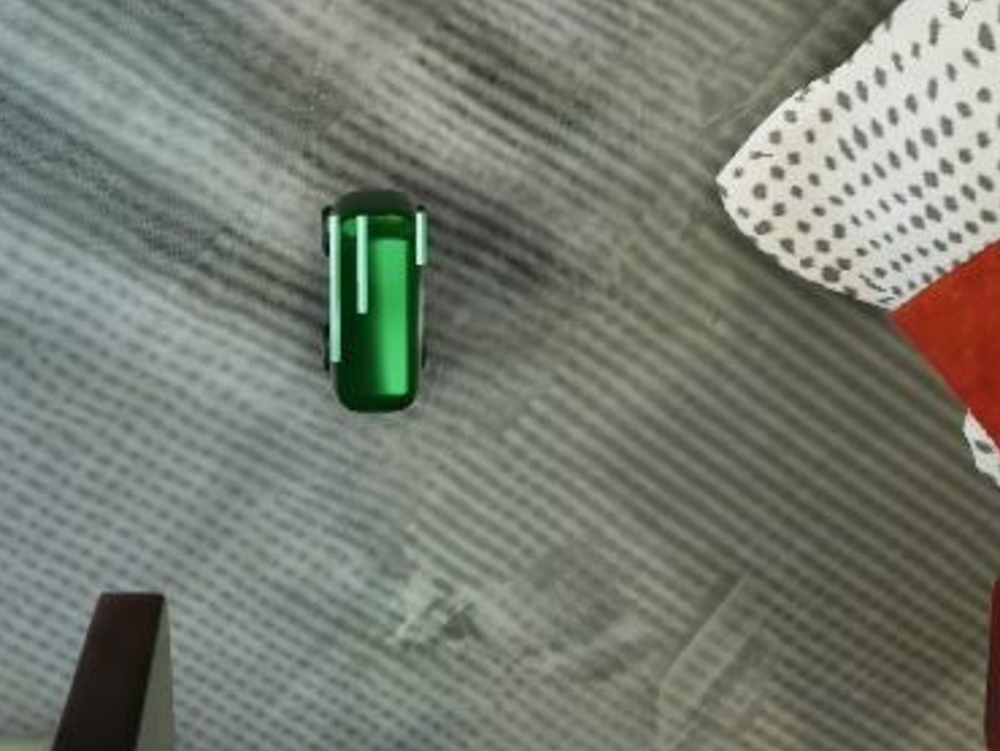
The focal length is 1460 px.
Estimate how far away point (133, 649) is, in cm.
13.8
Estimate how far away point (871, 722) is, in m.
0.46
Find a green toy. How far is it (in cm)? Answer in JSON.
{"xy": [368, 290], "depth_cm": 37.5}
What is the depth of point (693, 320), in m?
0.41
